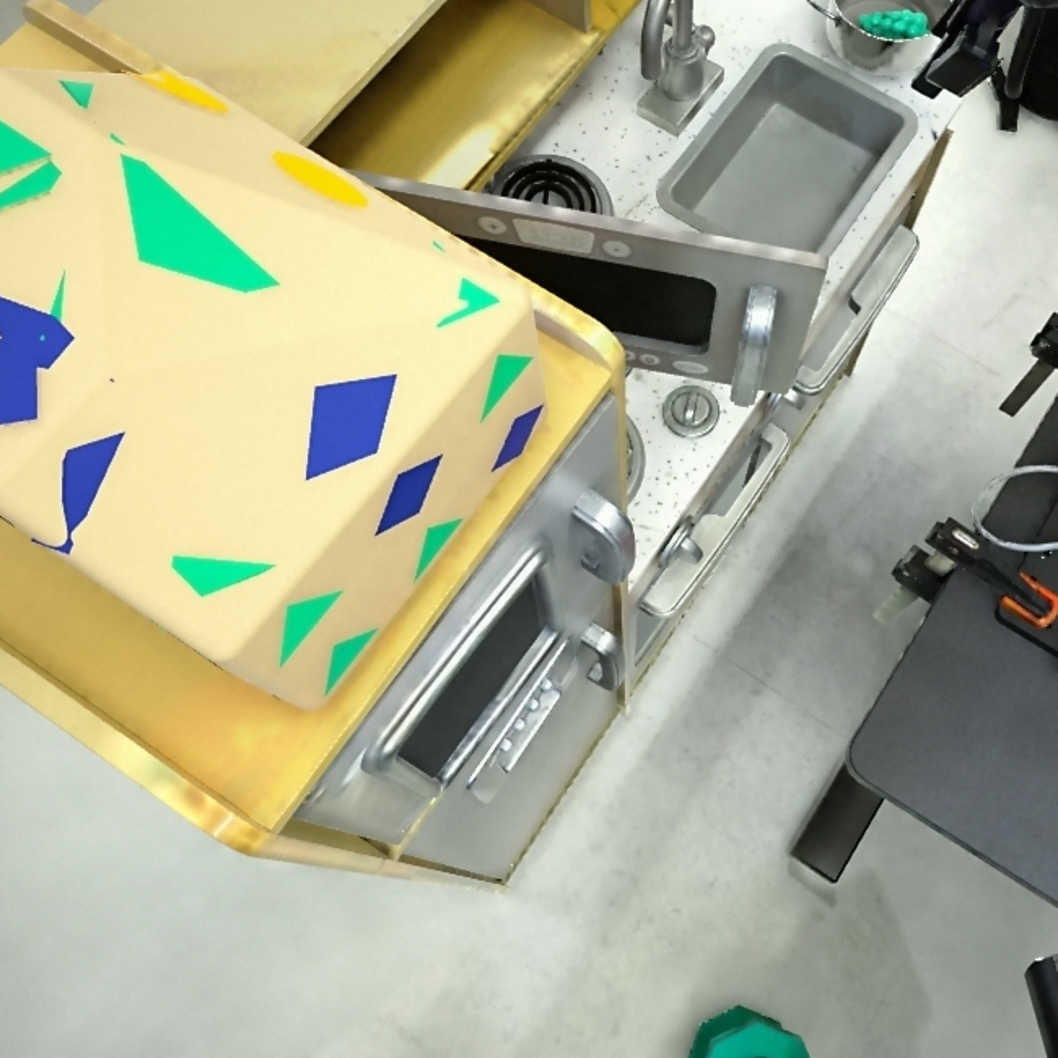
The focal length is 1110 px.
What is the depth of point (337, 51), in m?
0.631
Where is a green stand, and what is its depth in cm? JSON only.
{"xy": [747, 1047], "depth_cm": 116.5}
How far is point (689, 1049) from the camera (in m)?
1.354
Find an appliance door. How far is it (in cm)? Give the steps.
Position in the image: (437, 730)
Edges: (356, 834), (620, 480)
Size in the image = sqrt((620 - 356)**2 + (834 - 480)**2) = 442 px
Real size ~ 24.8 cm
Distance from the camera = focal length * real size / size in the image = 1110 * 24.8 / 442 = 62.3 cm
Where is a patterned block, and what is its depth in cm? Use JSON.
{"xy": [140, 424], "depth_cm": 34.7}
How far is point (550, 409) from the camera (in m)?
0.537
